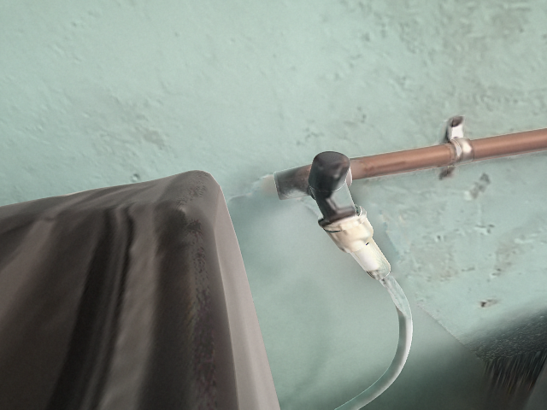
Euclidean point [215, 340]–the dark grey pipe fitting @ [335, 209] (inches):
6.8
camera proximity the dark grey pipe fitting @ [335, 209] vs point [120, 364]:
point [120, 364]
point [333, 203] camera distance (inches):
10.1
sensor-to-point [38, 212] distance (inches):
6.3
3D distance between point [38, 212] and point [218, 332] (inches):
4.5
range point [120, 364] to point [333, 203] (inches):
7.5
